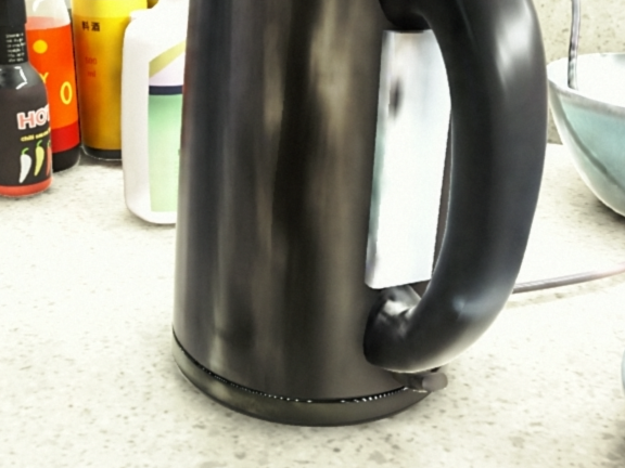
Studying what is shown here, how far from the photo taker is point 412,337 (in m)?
0.330

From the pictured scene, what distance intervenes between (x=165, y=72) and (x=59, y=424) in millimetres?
257

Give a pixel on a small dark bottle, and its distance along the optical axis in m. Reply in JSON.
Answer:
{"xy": [15, 96], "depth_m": 0.595}

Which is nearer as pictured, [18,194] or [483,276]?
[483,276]

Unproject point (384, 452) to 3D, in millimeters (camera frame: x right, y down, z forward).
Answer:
(32, 96, 370)

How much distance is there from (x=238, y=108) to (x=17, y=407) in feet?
0.591

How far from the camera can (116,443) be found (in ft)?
1.204

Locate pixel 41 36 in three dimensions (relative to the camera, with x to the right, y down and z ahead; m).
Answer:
(-0.213, -0.155, 0.630)

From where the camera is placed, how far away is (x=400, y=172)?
333 millimetres

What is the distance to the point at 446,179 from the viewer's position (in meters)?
0.358

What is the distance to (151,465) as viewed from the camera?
35.5 centimetres

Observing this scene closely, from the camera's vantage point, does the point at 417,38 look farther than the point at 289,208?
No

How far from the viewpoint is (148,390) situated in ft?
1.327

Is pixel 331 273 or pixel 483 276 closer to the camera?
pixel 483 276

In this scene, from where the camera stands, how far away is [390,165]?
1.081ft

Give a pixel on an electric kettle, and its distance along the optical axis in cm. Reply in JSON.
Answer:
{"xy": [371, 280], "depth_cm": 35.0}

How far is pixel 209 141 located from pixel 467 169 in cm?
12.1

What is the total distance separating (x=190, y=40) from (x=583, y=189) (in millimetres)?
433

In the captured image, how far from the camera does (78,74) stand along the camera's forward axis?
2.277 ft
